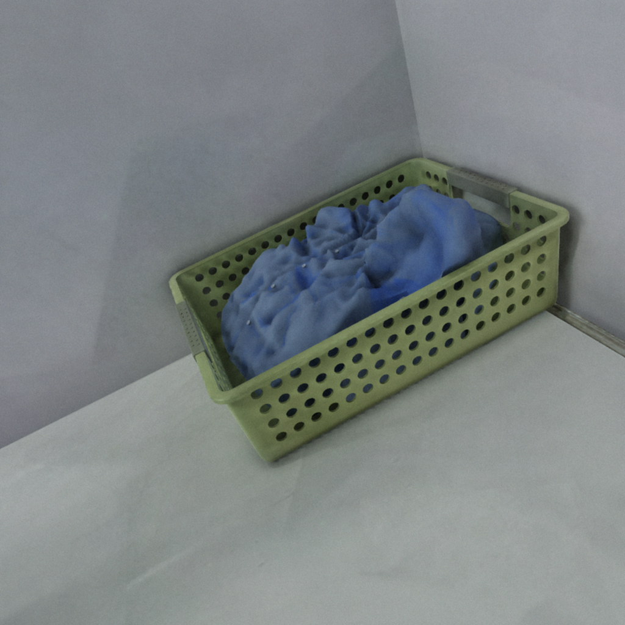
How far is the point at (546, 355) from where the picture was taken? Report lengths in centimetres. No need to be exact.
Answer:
37 centimeters
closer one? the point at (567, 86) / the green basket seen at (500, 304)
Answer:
the point at (567, 86)
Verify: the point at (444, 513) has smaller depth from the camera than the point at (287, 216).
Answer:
yes
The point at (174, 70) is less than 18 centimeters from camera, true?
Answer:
no
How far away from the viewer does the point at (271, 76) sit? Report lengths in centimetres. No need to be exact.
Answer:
44 centimeters
